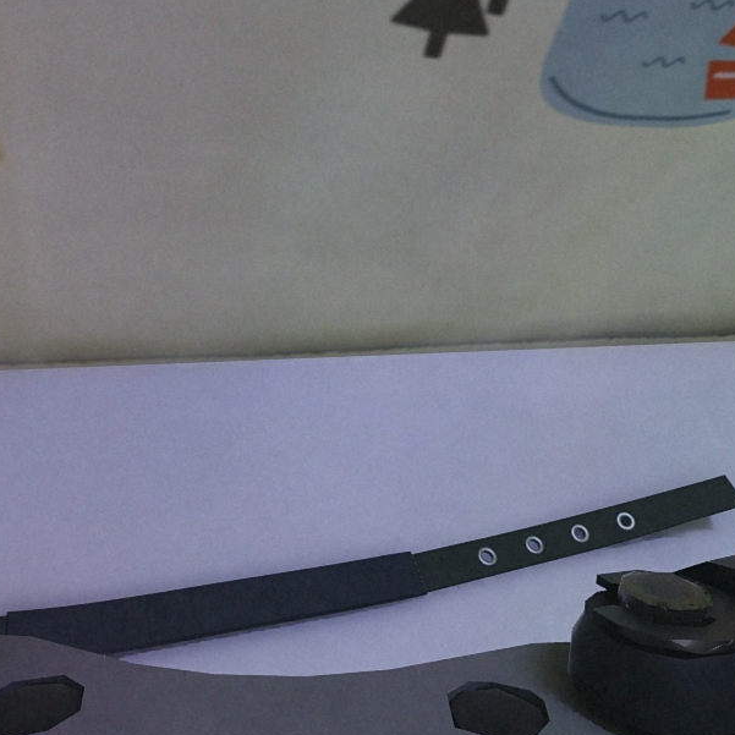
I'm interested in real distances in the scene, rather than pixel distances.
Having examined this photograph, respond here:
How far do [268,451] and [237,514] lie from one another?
38mm

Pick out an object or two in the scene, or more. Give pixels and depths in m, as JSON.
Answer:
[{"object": "straight black dog collar", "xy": [560, 541], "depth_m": 0.364}]

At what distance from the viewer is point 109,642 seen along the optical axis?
0.910 ft

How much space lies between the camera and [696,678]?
0.037m

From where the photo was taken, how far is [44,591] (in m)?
0.290

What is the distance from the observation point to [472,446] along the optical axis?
0.392 metres

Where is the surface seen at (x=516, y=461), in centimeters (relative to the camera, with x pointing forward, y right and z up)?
(39.4, 8.1, -5.1)

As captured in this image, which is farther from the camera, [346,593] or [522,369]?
[522,369]

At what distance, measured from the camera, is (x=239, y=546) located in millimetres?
323

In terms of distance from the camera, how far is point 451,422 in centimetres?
40.0

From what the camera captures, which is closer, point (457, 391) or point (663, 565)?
point (663, 565)

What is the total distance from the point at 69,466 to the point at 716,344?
1.390 feet

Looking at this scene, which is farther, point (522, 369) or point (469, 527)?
point (522, 369)

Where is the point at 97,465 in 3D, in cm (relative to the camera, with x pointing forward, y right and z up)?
(33.1, -12.5, -4.5)

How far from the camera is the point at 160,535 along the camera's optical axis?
0.317m

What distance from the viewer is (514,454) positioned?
1.301ft

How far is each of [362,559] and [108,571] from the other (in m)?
0.110

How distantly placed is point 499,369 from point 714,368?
0.163m
